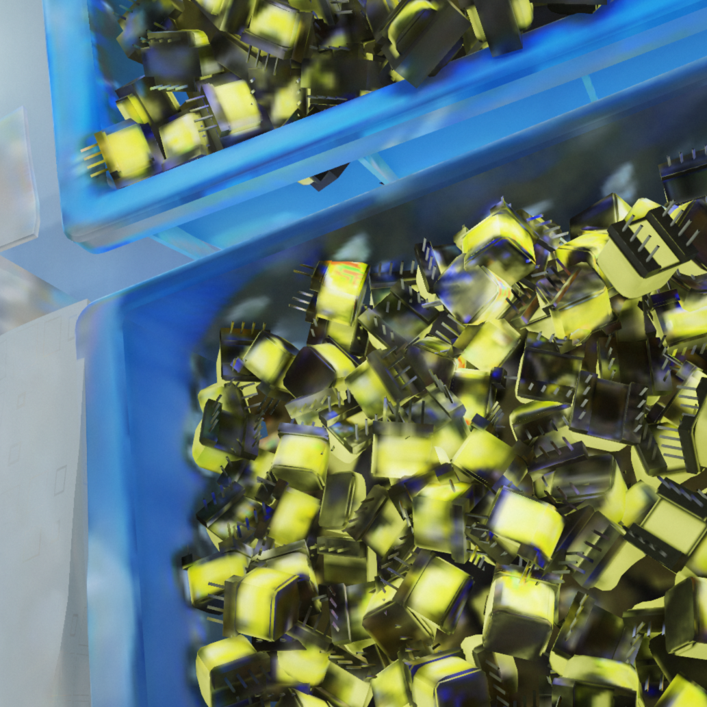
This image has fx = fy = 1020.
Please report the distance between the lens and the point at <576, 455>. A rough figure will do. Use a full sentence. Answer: The distance between the lens and the point at <576, 455> is 11 inches.
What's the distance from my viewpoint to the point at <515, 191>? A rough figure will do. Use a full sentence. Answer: The camera sees the point at <515, 191> at a depth of 12 inches.
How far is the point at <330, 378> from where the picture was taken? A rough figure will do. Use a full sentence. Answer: The camera sees the point at <330, 378> at a depth of 12 inches.
